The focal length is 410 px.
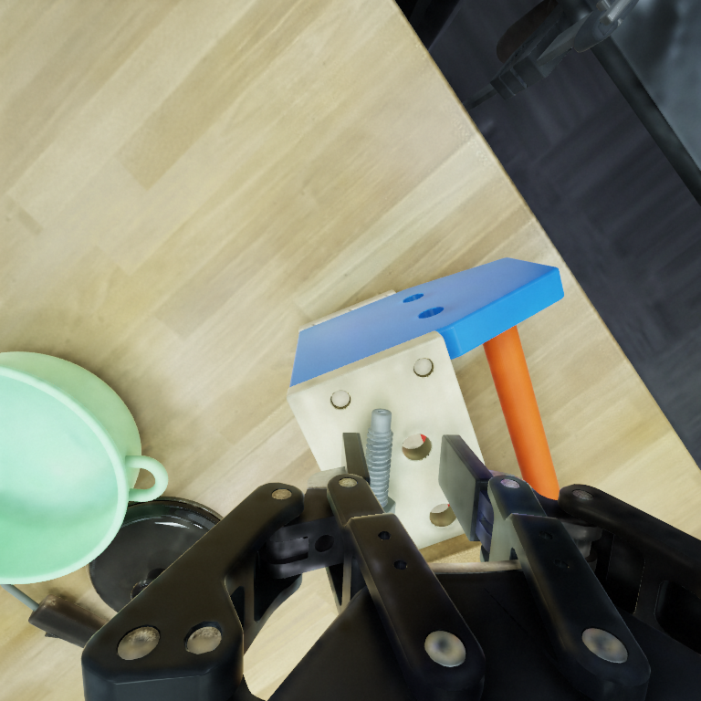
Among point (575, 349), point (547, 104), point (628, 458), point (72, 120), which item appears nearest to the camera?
point (72, 120)

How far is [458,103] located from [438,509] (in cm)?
28.9

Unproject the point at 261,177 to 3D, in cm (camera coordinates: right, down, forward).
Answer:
(-5.6, -10.8, 25.7)

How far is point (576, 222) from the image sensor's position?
3.396 ft

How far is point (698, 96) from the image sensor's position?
0.830ft

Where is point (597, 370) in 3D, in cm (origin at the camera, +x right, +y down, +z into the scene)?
(18.8, 1.5, 31.4)

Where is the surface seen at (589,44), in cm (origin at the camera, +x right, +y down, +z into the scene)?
(12.7, -16.3, 21.9)

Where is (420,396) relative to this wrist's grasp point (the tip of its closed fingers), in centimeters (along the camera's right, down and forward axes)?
(1.0, -2.3, 1.2)

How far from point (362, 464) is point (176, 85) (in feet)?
0.79

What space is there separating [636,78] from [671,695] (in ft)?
1.02

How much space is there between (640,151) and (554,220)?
248 mm

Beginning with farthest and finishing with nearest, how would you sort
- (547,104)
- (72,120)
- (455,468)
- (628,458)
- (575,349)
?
(547,104) → (628,458) → (575,349) → (72,120) → (455,468)

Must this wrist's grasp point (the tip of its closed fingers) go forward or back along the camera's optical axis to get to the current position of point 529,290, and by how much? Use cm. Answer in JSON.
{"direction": "forward", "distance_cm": 2.7}

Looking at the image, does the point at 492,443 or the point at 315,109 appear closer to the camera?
the point at 315,109

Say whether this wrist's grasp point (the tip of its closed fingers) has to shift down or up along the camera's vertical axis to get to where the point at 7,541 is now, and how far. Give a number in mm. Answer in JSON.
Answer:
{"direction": "down", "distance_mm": 92}

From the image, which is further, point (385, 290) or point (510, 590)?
point (385, 290)

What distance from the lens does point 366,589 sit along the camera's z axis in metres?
0.08

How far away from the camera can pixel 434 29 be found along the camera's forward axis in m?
0.59

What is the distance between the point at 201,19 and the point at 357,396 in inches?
9.02

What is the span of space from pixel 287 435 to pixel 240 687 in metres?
0.25

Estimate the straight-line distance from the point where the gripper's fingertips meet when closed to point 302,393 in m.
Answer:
0.05

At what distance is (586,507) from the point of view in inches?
4.31

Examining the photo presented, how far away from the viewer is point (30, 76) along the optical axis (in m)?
0.23

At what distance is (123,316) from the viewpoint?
277 mm

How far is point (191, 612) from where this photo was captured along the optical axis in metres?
0.07

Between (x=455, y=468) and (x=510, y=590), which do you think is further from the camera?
(x=455, y=468)

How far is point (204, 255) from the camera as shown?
0.27 m
